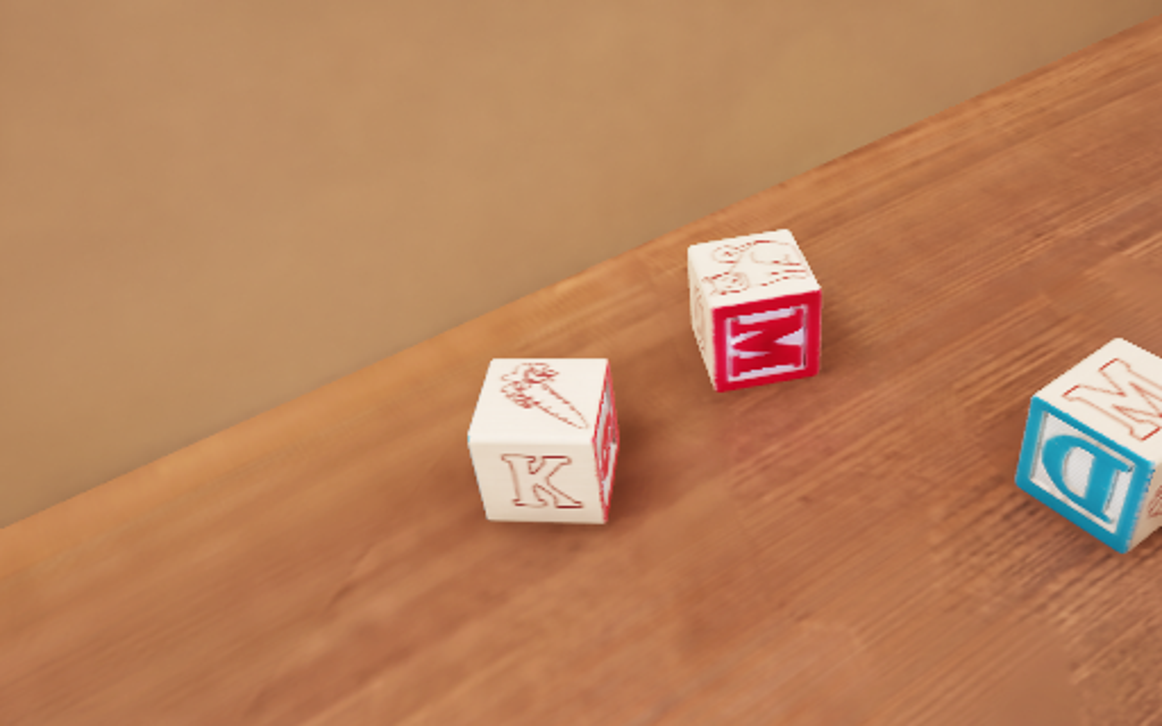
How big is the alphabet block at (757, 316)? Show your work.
True size ≈ 4.1 cm
Endpoints: (744, 236), (769, 383)
Size in pixels = √((769 - 744)² + (383 - 236)²) = 149 px
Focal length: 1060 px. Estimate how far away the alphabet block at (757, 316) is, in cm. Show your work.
Depth = focal length · true size / size in pixels = 1060 · 4.1 / 149 = 29.2 cm
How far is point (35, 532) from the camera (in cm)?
28.2
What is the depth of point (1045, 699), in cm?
21.1
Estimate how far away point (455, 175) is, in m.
0.30
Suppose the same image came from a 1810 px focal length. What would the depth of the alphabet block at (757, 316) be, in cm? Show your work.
Depth = focal length · true size / size in pixels = 1810 · 4.1 / 149 = 49.8 cm
